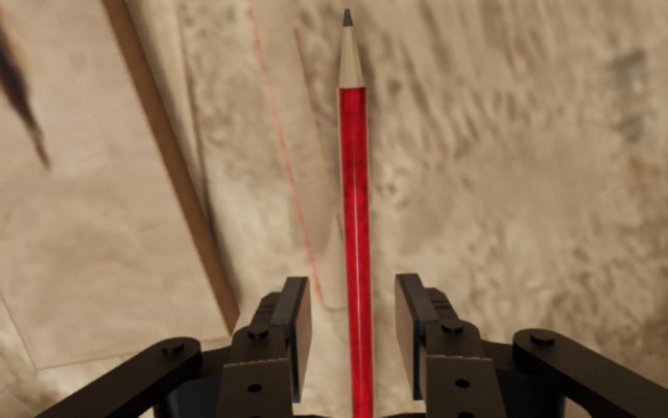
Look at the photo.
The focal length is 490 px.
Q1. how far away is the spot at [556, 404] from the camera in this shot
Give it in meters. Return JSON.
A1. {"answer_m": 0.103}

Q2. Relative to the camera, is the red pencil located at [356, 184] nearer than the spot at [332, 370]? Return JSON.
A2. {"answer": true}

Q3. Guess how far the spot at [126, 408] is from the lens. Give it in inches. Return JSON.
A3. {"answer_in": 3.5}

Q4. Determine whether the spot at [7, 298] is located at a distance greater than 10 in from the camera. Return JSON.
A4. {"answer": false}

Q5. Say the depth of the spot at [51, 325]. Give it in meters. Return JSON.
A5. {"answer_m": 0.173}

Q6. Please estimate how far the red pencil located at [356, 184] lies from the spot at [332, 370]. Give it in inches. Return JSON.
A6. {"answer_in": 3.2}

